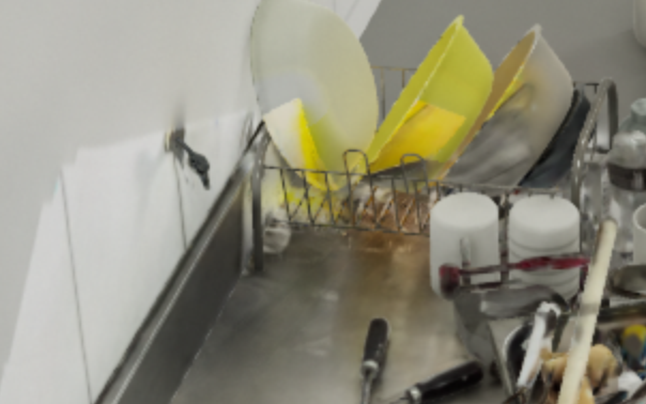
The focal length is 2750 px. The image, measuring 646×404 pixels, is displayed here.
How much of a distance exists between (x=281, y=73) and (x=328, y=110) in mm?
79

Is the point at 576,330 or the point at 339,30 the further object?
the point at 339,30

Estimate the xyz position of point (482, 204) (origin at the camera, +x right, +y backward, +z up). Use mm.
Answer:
(196, -3387, -3)

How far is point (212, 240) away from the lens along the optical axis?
3.36 meters

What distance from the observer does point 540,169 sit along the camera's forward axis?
3479mm

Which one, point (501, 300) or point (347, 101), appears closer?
point (501, 300)

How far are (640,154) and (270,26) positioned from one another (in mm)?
496

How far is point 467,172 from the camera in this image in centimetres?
345.8

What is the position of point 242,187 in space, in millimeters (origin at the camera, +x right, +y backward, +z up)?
(-101, -3464, 19)

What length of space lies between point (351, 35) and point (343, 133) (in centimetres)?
16.0

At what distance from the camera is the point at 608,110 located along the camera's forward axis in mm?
3622

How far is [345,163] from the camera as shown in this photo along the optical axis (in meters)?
3.42

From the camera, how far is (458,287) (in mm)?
3273

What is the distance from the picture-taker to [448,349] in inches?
130.69

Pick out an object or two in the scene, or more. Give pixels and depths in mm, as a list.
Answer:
- white bowl (315,92): 3473 mm

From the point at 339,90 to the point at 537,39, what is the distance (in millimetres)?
268

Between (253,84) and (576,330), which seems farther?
(253,84)

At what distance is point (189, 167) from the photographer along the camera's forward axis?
3283 millimetres
